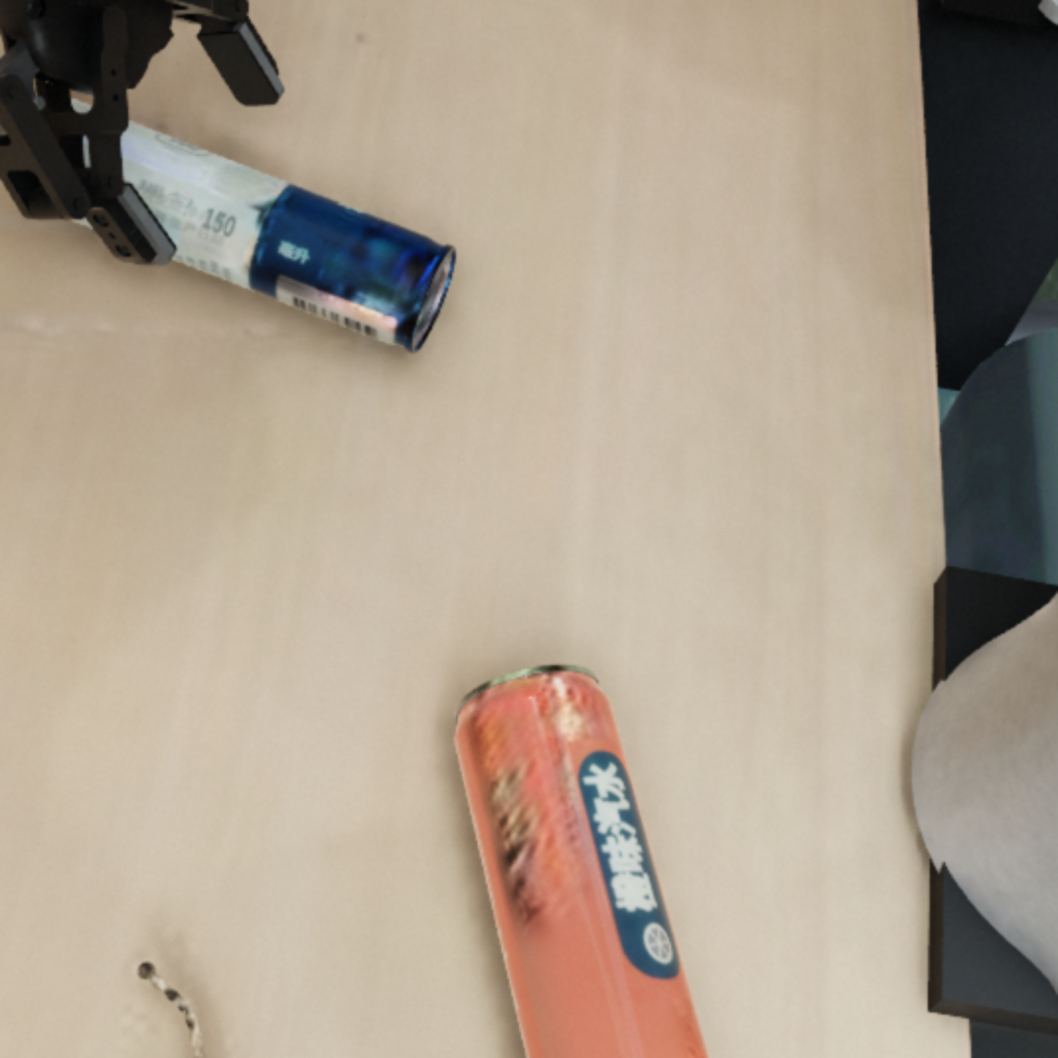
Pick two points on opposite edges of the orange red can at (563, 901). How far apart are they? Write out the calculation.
True size ~ 5.5 cm
Endpoints: (495, 919), (658, 878)
Size in pixels = sqrt((658 - 495)**2 + (919 - 878)**2) = 168 px
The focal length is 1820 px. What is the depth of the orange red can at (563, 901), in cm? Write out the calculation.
Distance from the camera = focal length * true size / size in pixels = 1820 * 5.5 / 168 = 59.6 cm
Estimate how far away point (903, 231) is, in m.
0.826
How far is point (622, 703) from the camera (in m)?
0.683
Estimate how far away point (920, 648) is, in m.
0.712
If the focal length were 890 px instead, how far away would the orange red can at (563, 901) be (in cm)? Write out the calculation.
Distance from the camera = focal length * true size / size in pixels = 890 * 5.5 / 168 = 29.1 cm
